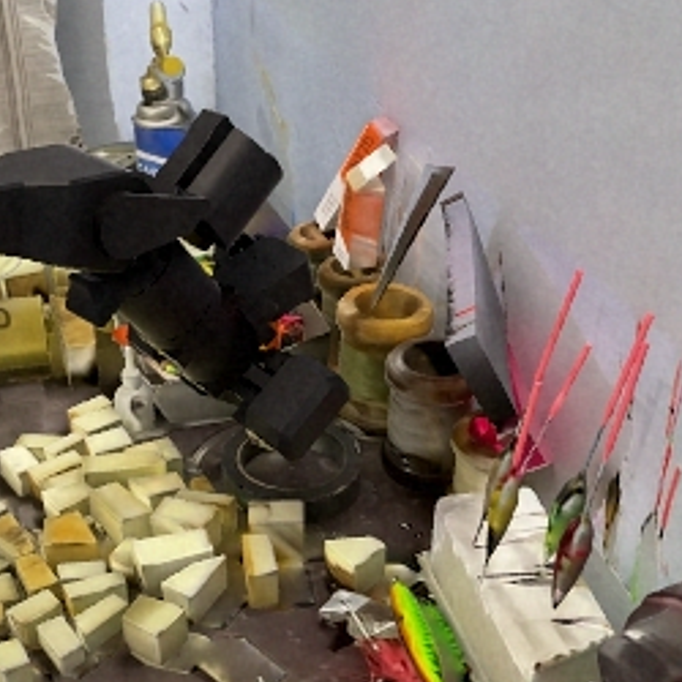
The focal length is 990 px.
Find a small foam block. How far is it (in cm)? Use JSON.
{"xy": [165, 522], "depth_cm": 70.0}
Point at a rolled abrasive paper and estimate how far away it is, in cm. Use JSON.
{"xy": [15, 320], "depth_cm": 88.0}
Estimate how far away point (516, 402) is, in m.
0.647
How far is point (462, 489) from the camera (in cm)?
72.4
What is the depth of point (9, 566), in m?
0.700
